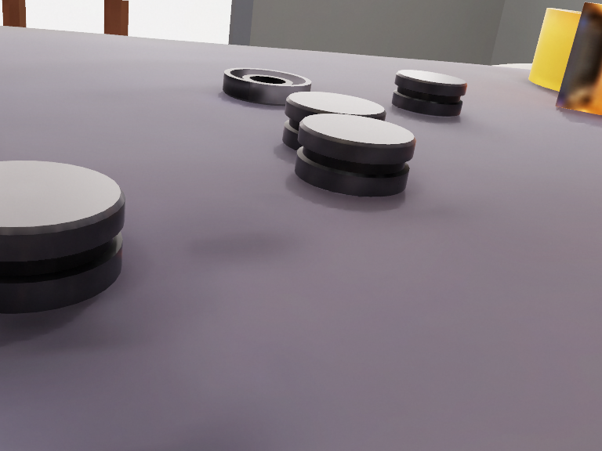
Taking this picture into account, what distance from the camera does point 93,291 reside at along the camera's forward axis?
0.11 meters

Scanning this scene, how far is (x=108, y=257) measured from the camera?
0.11m

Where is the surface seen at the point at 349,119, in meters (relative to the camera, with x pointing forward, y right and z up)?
(0.193, 0.015, 0.032)

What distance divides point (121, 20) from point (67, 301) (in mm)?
979

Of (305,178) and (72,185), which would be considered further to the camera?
(305,178)

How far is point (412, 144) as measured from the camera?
0.18 m

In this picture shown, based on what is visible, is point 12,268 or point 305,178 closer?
point 12,268

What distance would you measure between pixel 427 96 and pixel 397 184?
0.13 metres

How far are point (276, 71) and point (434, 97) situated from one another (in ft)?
0.25

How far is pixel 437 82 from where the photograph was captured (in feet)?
0.95

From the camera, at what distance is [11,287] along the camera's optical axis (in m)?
0.10

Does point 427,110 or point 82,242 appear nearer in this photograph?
point 82,242

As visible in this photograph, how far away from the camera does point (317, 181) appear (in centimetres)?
17.7

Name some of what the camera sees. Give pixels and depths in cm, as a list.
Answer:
- black disc (385,148): 17.0 cm

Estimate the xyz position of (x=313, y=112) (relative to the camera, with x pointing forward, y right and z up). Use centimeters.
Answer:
(20.1, 0.4, 3.6)

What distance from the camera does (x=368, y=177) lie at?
173mm

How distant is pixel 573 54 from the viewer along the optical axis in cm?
35.7
